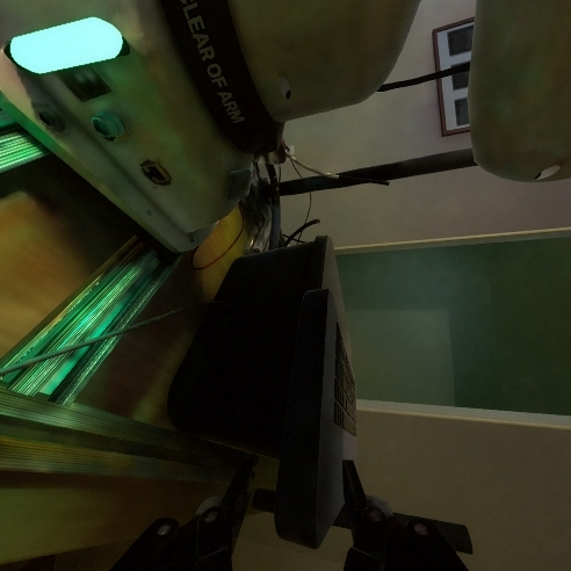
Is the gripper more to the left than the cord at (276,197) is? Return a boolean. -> false
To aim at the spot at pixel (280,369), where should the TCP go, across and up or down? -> Slide 2.4 centimeters left and 4.4 centimeters up.
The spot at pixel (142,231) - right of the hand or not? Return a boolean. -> false
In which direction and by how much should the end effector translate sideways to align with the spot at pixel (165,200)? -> My estimate is 12.9 centimeters left.
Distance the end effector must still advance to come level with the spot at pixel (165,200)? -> Something like 3.6 centimeters.
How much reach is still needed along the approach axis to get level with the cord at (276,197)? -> Close to 24.3 centimeters.
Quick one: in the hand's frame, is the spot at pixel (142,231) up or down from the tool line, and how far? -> It's 18.1 centimeters up.
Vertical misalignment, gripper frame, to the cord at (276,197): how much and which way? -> Should be 32.5 centimeters up.
